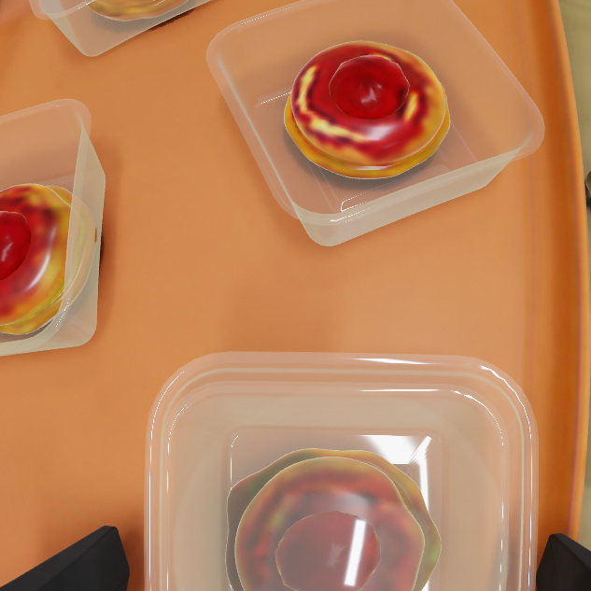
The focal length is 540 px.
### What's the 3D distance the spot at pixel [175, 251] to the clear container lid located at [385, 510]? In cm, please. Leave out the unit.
9.4

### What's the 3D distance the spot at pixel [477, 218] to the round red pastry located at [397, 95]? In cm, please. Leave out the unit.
4.1

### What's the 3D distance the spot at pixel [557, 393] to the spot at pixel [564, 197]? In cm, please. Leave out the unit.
5.4

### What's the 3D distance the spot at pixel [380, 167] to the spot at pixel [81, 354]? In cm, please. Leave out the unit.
9.4

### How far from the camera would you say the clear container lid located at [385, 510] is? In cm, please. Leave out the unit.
7.9

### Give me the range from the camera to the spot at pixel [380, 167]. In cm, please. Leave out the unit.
13.8

